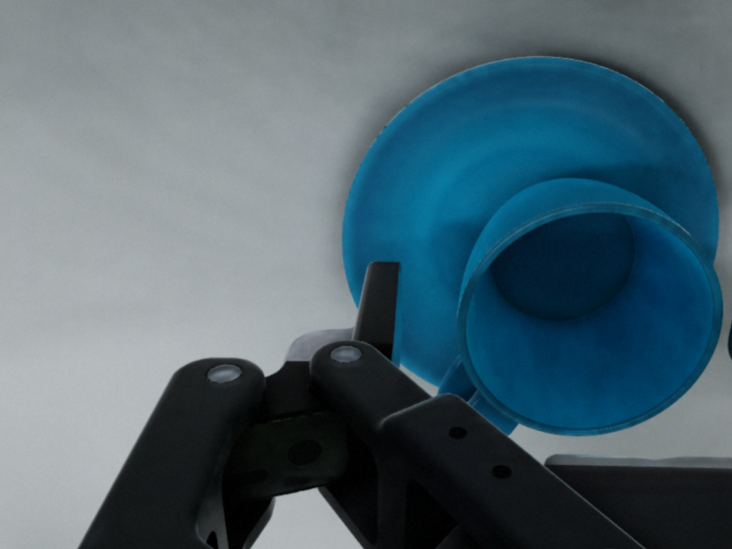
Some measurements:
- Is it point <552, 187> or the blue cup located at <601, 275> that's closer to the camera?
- Point <552, 187>, by the look of it.
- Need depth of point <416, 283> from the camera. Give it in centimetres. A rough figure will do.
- Somewhere near 20 centimetres.
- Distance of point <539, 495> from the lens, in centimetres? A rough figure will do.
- It's roughly 8 centimetres from the lens.
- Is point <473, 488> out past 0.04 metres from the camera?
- Yes
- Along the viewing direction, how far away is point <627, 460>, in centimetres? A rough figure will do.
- It's 10 centimetres away.
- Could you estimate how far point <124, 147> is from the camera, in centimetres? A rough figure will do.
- I'd estimate 20 centimetres.
